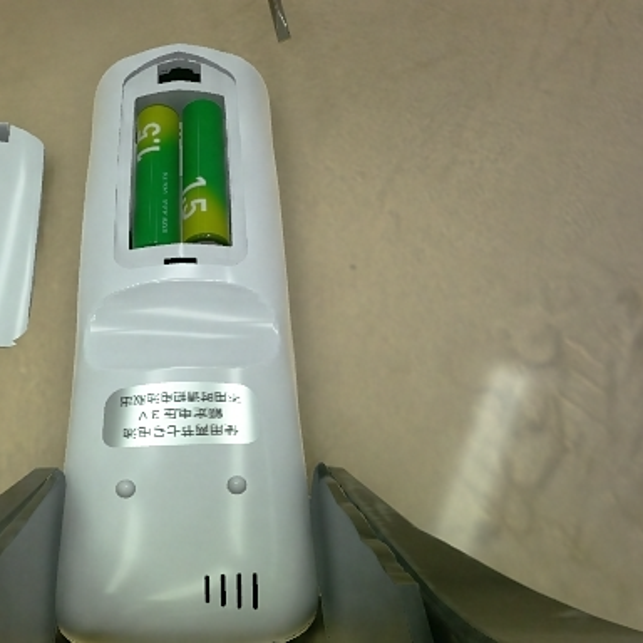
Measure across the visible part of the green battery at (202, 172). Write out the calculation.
Physical size ≈ 1.0 cm
Edge pixels: (181, 173), (225, 172)
Apparent size = √((225 − 181)² + (173 − 172)²) = 44 px
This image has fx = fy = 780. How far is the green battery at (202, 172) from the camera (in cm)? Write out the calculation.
Distance from the camera = focal length × physical size ÷ apparent size = 780 × 1.0 ÷ 44 = 17.7 cm
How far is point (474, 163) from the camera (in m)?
0.202
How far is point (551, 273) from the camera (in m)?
0.182
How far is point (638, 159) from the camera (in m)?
0.202
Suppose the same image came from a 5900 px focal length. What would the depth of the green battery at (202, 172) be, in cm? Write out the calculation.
Distance from the camera = focal length × physical size ÷ apparent size = 5900 × 1.0 ÷ 44 = 134.1 cm
